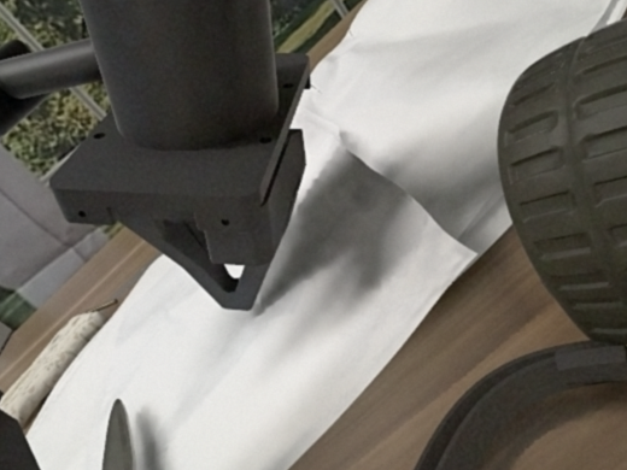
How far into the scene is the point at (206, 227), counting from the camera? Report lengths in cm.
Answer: 15.9cm
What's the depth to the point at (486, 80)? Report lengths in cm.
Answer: 28.1cm
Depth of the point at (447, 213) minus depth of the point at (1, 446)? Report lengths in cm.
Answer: 9.0cm
